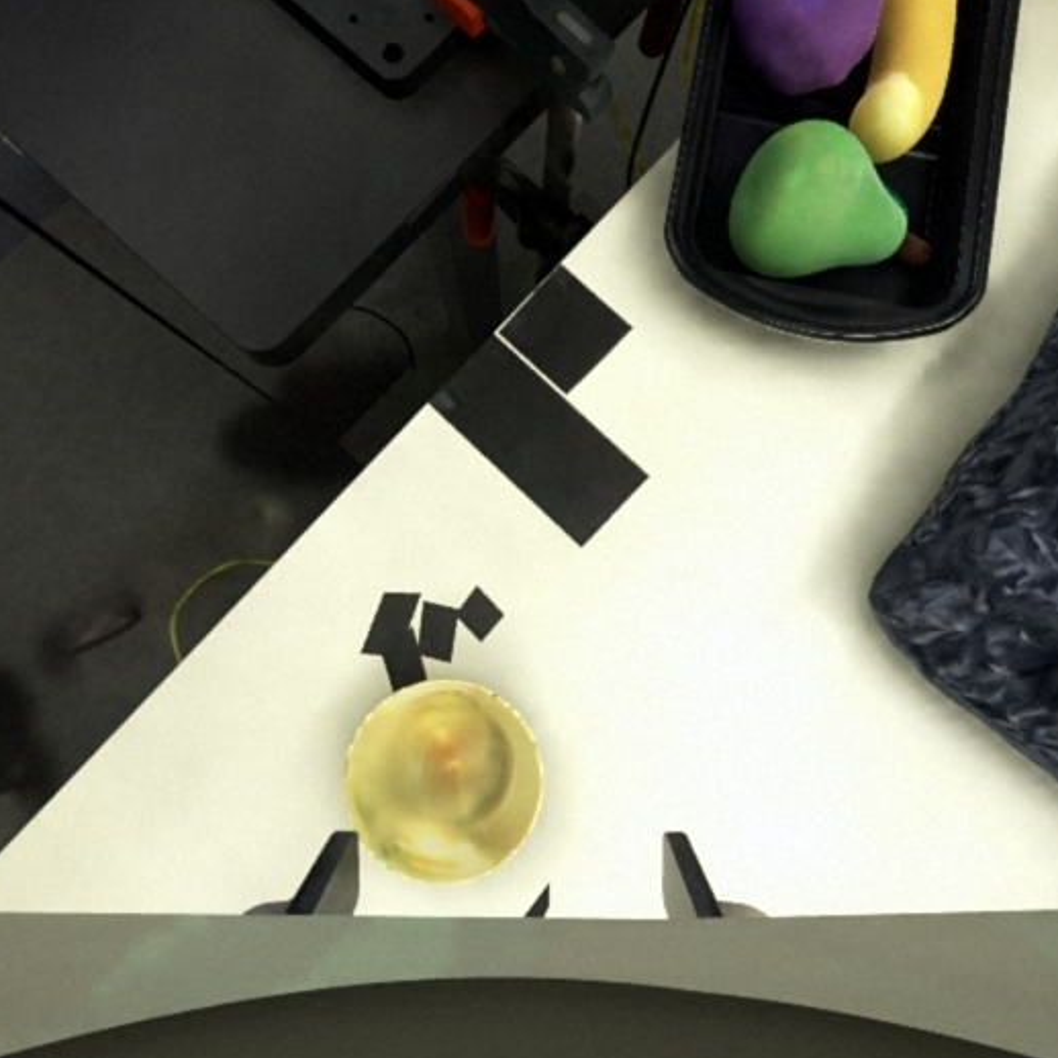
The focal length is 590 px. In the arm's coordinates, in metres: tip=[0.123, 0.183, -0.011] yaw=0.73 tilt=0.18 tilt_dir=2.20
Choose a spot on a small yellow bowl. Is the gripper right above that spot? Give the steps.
Small yellow bowl: pixel (425, 807)
Where the gripper would land: (514, 757)
Offset right in the picture ≈ -0.040 m
Offset up in the picture ≈ -0.023 m
Picture right, in the arm's axes = (cos(yaw), sin(yaw)) = (cos(0.73), sin(0.73)) = (0.745, 0.667)
Picture up, in the arm's axes = (-sin(yaw), cos(yaw)) = (-0.667, 0.745)
Move = offset right × picture right + offset up × picture up = -0.040 × (0.745, 0.667) + (-0.023) × (-0.667, 0.745) = (-0.014, -0.044) m
Target = tip + move = (0.123, 0.183) + (-0.014, -0.044) = (0.109, 0.139) m
Distance to move = √((-0.014)² + (-0.044)²) = 0.046 m
Lined up (within 0.02 m)? 0.046 ≥ 0.02, so no
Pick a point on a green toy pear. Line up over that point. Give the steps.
Green toy pear: pixel (777, 227)
Where the gripper would land: (514, 757)
Offset right in the picture ≈ 0.113 m
Offset up in the picture ≈ 0.233 m
Picture right, in the arm's axes = (cos(yaw), sin(yaw)) = (cos(0.73), sin(0.73)) = (0.745, 0.667)
Picture up, in the arm's axes = (-sin(yaw), cos(yaw)) = (-0.667, 0.745)
Move = offset right × picture right + offset up × picture up = 0.113 × (0.745, 0.667) + 0.233 × (-0.667, 0.745) = (-0.071, 0.249) m
Target = tip + move = (0.123, 0.183) + (-0.071, 0.249) = (0.052, 0.432) m
Distance to move = √((-0.071)² + 0.249²) = 0.259 m
Lined up before the move (within 0.02 m)? 0.259 ≥ 0.02, so no
